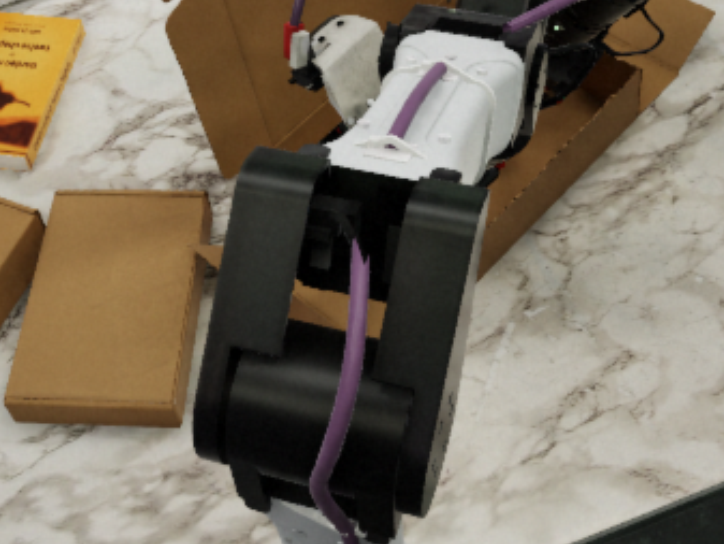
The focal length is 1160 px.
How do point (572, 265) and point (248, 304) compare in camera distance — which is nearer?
point (248, 304)

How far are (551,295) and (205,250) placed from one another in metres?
0.275

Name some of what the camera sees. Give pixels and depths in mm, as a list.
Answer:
- brown cardboard box (102, 315): 896 mm

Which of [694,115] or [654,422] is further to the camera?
[694,115]

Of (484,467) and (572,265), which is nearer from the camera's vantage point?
(484,467)

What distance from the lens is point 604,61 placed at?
0.997 m

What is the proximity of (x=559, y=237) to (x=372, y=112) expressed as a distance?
489 millimetres

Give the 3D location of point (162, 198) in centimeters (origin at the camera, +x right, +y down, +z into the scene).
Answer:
(-16.7, -6.1, 95.9)

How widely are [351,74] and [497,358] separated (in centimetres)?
26.2

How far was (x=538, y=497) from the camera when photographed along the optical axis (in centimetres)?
83.3

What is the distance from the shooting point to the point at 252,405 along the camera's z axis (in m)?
0.428

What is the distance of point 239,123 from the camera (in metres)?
0.899

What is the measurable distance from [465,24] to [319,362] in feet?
0.796

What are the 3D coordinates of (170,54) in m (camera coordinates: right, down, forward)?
(-0.183, -0.208, 1.098)

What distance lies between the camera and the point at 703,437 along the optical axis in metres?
0.854

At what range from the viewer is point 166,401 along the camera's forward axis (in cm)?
85.3

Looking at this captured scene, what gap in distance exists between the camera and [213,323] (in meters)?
0.429

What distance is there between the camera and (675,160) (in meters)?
0.995
